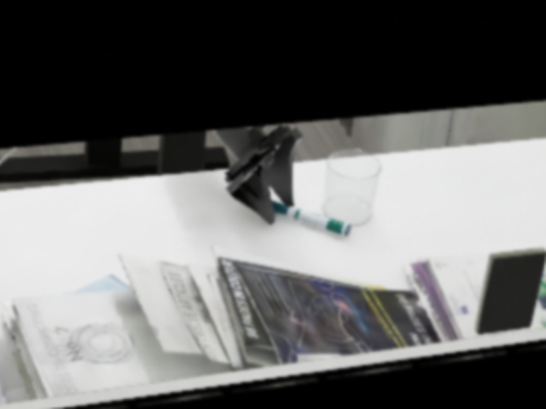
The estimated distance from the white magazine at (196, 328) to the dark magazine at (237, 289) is 0.3 feet.
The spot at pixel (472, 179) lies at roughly 8.7 feet from the camera.
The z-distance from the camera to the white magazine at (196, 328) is 7.0 feet.
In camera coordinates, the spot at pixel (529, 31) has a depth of 6.1 feet.
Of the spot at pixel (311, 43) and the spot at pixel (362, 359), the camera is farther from the spot at pixel (362, 359).
